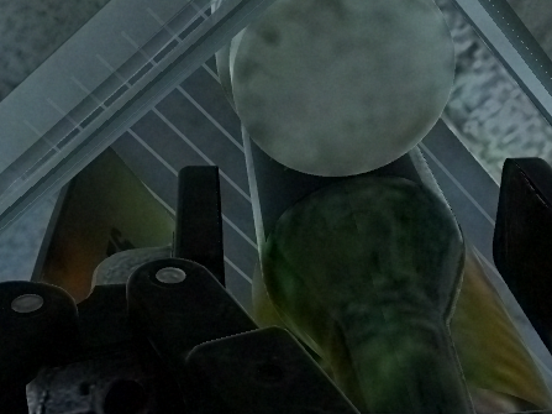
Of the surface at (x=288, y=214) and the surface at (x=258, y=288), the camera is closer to the surface at (x=288, y=214).
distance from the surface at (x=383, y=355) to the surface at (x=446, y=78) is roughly 0.059 meters
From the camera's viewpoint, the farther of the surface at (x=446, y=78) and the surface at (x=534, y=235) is the surface at (x=446, y=78).
